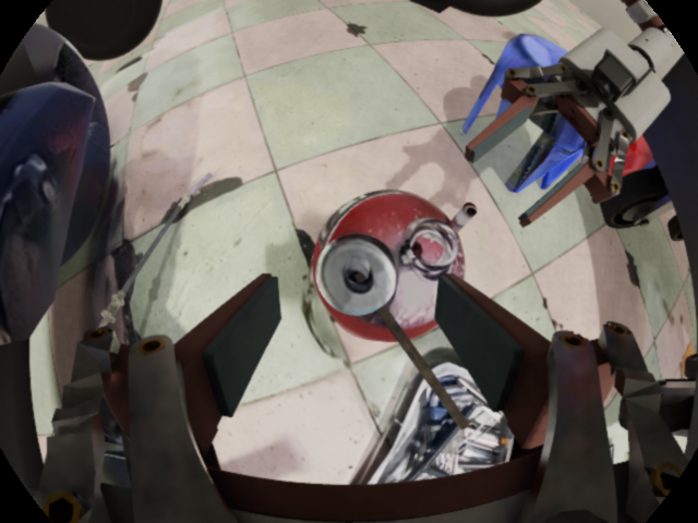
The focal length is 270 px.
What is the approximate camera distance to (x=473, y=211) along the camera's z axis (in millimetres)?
161

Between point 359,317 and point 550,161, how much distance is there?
1.074 ft

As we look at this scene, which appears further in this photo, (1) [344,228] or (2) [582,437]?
(1) [344,228]

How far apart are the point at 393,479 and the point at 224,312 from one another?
0.34 m

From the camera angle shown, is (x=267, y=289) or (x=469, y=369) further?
(x=267, y=289)

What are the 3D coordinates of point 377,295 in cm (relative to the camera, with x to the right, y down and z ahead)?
(1.4, 1.7, 13.0)

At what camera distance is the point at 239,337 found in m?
0.07

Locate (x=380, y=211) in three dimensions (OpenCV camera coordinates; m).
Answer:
(0.021, -0.033, 0.179)

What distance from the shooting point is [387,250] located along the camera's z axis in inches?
5.39

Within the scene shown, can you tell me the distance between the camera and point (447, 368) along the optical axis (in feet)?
0.91

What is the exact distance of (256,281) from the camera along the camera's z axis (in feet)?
0.32

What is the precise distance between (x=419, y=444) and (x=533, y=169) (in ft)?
1.28

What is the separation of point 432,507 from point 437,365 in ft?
0.94

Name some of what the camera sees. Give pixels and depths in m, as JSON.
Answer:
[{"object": "red canister", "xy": [356, 257], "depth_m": 0.136}]

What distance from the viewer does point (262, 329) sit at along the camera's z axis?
85 millimetres

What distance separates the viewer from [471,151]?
6.03 inches

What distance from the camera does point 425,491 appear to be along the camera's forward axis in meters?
0.02

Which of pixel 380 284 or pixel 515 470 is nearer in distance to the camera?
pixel 515 470
